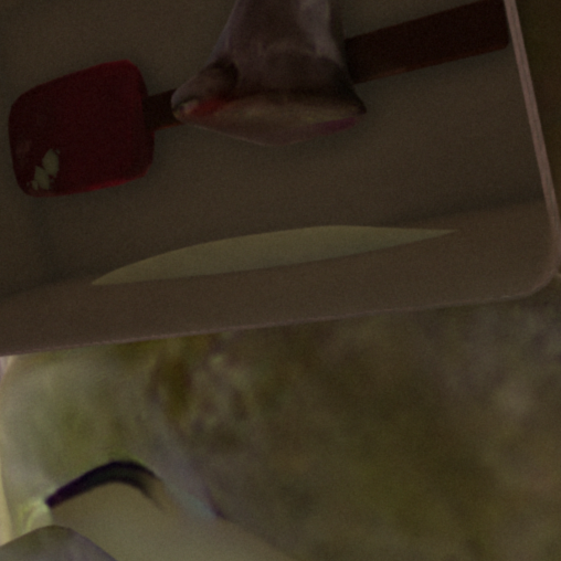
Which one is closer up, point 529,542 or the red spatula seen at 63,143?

point 529,542

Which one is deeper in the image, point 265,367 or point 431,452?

point 265,367

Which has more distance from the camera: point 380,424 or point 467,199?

point 467,199

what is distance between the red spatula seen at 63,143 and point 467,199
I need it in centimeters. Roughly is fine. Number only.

20

